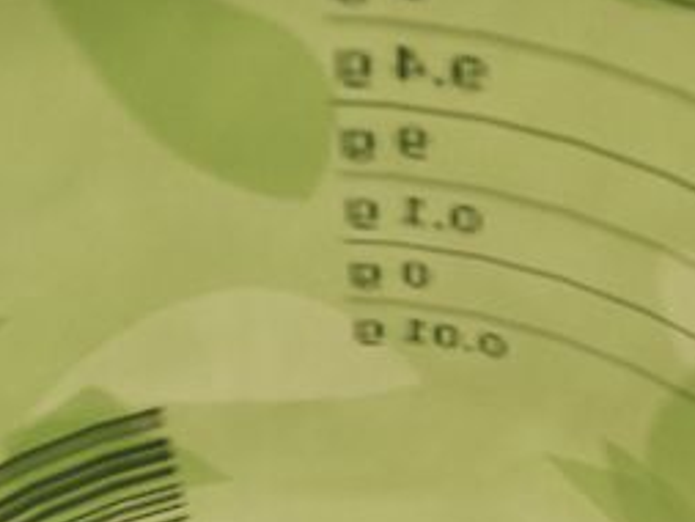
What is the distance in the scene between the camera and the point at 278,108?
0.250 feet

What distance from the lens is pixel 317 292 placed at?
0.286ft

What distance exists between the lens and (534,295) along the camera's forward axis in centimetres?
8.3

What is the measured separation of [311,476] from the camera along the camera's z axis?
0.334ft

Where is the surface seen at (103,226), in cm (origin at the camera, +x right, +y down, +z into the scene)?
(-1.2, -0.2, 8.1)

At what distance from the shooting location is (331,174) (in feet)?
0.261

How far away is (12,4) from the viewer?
2.73 inches

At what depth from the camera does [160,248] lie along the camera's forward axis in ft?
0.273

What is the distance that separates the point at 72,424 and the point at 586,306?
0.097 feet

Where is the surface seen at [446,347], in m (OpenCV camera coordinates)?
(0.005, 0.005, 0.089)

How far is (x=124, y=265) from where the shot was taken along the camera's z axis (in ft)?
0.275

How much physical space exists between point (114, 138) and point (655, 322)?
0.027 metres

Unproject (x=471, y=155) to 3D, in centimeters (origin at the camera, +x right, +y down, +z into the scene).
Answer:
(0.6, -0.5, 7.7)

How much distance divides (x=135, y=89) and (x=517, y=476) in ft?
0.119

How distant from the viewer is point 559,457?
94 millimetres
